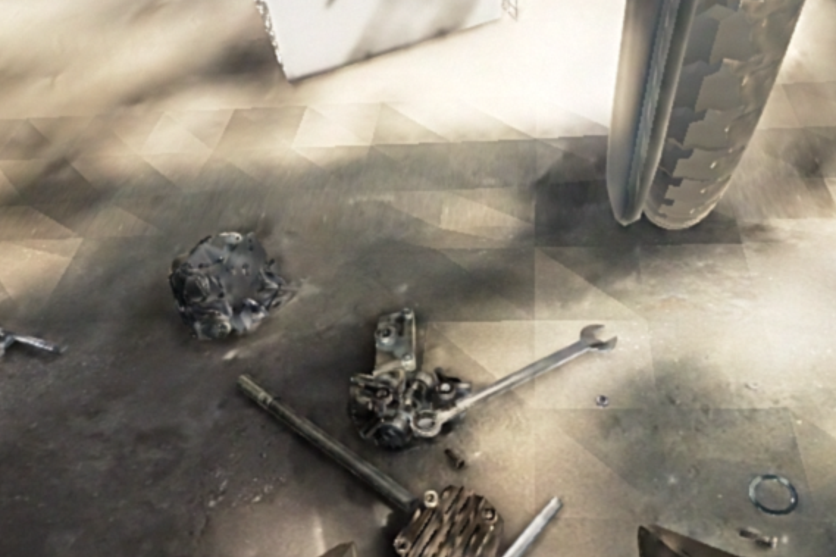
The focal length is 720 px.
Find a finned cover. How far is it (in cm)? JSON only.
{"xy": [450, 535], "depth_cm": 61.5}
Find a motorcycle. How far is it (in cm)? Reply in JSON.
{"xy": [685, 108], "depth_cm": 49.4}
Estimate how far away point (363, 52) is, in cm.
120.1
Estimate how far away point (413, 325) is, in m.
0.785
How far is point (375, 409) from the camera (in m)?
0.708
